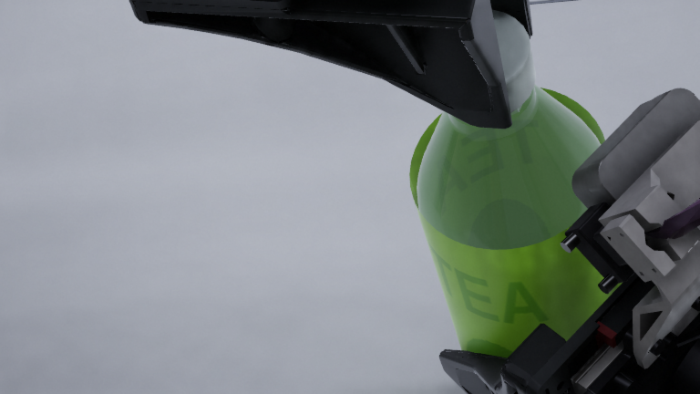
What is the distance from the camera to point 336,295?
3.262 ft

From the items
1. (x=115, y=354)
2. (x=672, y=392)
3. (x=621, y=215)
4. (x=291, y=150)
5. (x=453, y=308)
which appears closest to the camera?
(x=621, y=215)

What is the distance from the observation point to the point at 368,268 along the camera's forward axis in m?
1.00

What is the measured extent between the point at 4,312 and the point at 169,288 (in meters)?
0.07

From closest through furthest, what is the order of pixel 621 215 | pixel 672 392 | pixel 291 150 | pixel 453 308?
pixel 621 215
pixel 672 392
pixel 453 308
pixel 291 150

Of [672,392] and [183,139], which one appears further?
[183,139]

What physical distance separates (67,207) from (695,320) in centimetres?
34.9

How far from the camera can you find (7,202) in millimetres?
1041

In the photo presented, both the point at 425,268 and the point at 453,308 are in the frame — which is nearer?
the point at 453,308

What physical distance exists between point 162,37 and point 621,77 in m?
0.21

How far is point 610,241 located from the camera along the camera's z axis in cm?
70.4

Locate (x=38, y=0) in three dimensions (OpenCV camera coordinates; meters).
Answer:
(-0.143, -0.090, 1.136)

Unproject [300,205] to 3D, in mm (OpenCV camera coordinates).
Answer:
(-21, 4, 1032)

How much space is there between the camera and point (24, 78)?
1.10 meters

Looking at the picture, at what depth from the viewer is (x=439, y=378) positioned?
0.96 meters

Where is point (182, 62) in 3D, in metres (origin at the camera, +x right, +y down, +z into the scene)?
(-0.074, -0.060, 1.101)

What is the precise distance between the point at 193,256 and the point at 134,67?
4.87 inches

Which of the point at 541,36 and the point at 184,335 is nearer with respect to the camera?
the point at 184,335

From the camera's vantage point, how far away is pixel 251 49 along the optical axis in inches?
43.50

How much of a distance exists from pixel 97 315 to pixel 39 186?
82 mm

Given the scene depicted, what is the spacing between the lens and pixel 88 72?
1.10 meters

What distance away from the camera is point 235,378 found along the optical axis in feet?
3.17

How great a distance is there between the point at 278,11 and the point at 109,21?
1.462 feet
